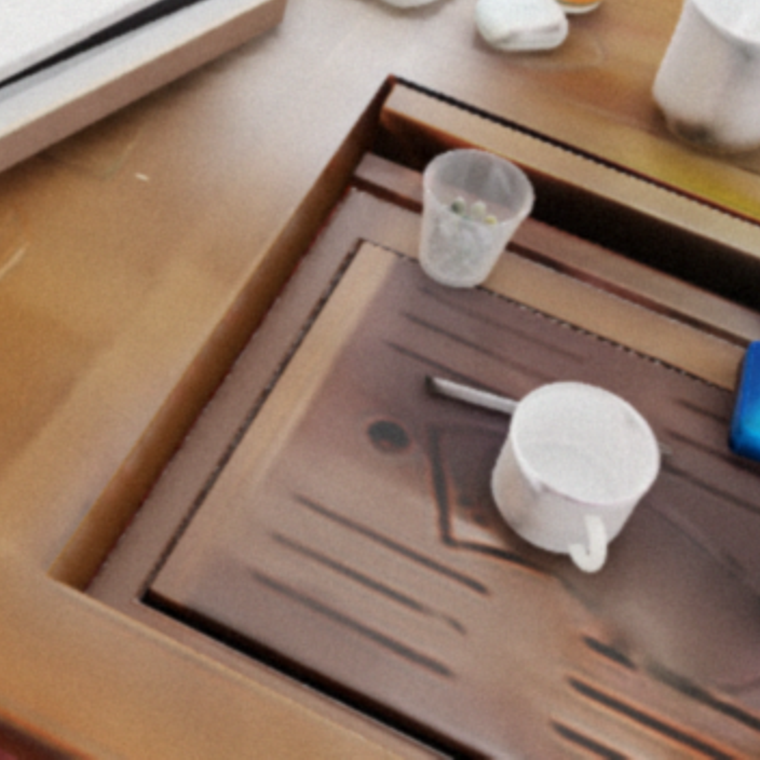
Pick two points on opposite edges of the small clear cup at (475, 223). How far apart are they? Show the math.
Actual span ≈ 8.2 cm
Endpoints: (472, 286), (480, 151)
Span in the image = sqrt((480 - 472)^2 + (286 - 151)^2) = 135 px
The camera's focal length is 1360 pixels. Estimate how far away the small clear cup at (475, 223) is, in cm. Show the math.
Distance = focal length * actual span / span in the image = 1360 * 8.2 / 135 = 82.6 cm
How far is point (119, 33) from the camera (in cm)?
82.9
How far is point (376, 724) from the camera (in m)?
0.65
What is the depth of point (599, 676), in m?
0.67
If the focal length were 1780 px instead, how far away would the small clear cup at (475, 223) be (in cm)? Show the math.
Distance = focal length * actual span / span in the image = 1780 * 8.2 / 135 = 108.1 cm
